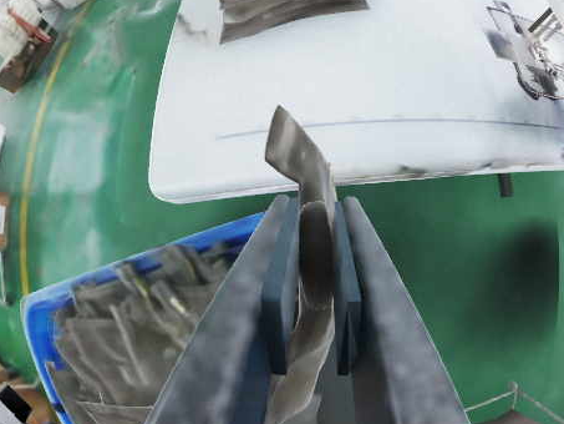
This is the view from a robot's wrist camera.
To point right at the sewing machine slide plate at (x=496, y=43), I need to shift twenty-eight centimetres to the right and seventeen centimetres up.
